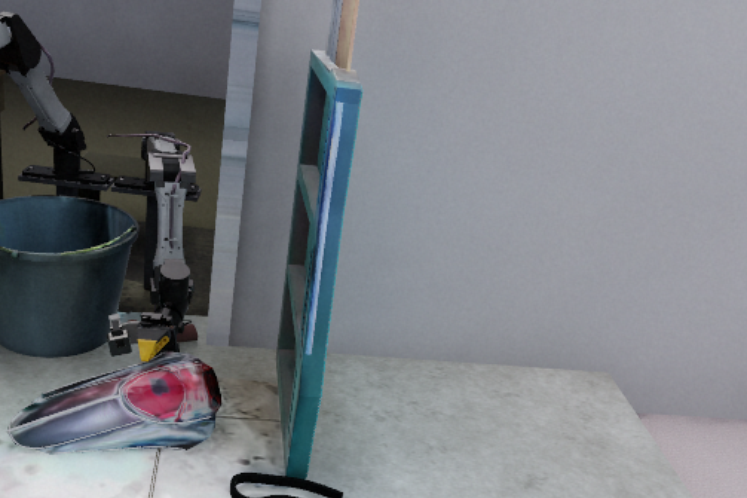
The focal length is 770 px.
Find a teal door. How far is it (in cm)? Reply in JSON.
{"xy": [317, 238], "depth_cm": 116.6}
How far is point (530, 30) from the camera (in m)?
1.523
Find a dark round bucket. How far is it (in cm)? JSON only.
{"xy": [48, 259], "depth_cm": 144.0}
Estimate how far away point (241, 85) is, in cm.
149.0
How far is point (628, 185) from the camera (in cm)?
168.5
